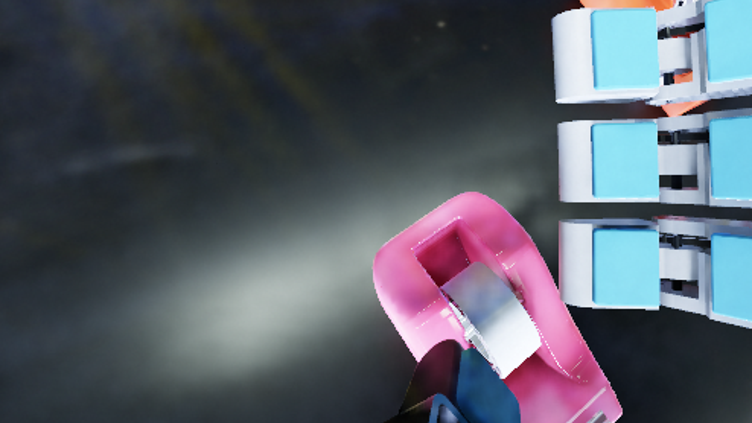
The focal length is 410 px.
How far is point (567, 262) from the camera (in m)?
0.124
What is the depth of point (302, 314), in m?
0.166
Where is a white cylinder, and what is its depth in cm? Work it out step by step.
Location: (493, 327)
Endpoints: (473, 330), (519, 300)
Apparent size = sqrt((519 - 473)^2 + (330 - 300)^2) = 55 px
Actual size ≈ 1.7 cm
Depth = focal length * actual size / apparent size = 410 * 1.7 / 55 = 12.7 cm
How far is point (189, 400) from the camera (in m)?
0.152
